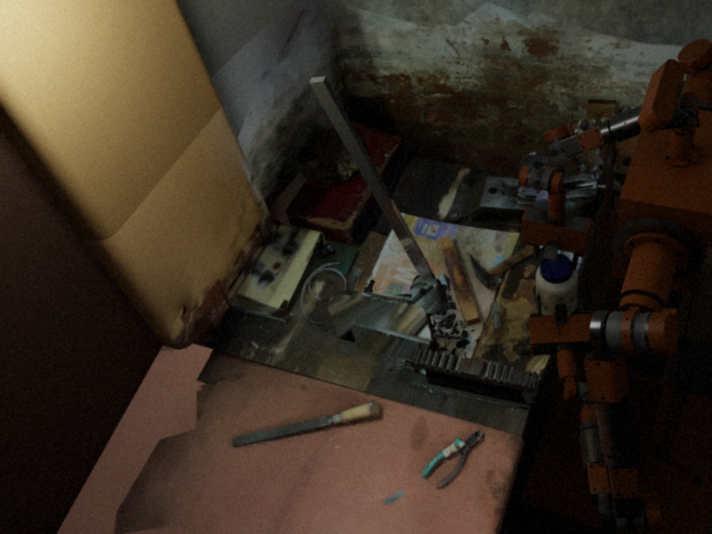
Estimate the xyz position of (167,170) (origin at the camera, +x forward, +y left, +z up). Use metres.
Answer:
(1.953, 0.475, 0.244)

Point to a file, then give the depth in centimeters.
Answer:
(353, 414), 197.9 centimeters

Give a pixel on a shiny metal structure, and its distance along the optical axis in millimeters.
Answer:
(355,317), 2080 millimeters

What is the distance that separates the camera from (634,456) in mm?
1476

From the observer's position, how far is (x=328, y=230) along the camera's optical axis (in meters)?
2.42

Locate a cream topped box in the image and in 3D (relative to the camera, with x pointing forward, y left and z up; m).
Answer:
(293, 250), at (2.388, 0.193, 0.050)

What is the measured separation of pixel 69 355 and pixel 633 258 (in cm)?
132.8

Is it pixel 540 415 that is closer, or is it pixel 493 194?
pixel 493 194

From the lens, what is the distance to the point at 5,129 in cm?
159.2

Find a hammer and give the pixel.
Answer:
(519, 256)

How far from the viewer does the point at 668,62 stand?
142.9 centimetres

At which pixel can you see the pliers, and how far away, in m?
(471, 441), 1.891 m

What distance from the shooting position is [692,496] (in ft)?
8.16

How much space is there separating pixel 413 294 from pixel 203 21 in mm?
914

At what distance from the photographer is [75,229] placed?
6.086 ft

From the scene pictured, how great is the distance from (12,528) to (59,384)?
1.143 ft

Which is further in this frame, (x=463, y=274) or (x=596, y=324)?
(x=463, y=274)

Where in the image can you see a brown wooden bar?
[459,289]

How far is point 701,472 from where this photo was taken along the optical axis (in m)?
2.53

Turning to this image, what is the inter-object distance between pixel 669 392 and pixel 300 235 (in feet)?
4.62

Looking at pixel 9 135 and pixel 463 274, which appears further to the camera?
pixel 463 274

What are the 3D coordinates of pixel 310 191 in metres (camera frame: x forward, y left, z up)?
(2.457, 0.145, 0.239)

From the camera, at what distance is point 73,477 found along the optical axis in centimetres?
200.3
